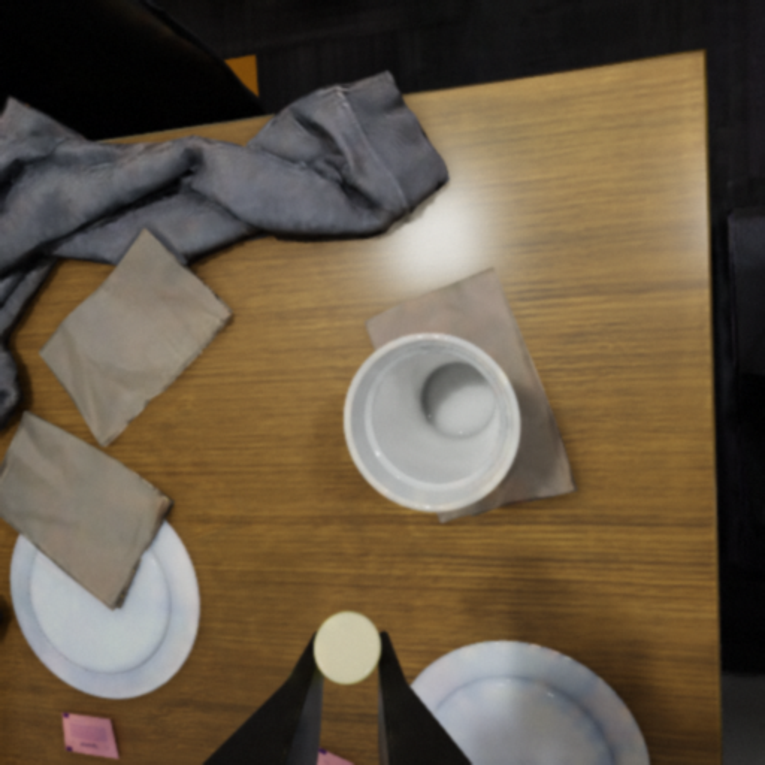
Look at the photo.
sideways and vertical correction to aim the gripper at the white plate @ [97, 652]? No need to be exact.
Shift it 24 centimeters to the left and 18 centimeters down.
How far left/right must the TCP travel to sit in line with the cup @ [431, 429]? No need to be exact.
Looks like 4 centimeters to the right.
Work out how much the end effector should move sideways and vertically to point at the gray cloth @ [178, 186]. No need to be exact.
Go 15 centimeters to the left and 21 centimeters up.
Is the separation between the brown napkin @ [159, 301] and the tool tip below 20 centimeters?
nope
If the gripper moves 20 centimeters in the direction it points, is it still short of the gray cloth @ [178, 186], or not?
yep
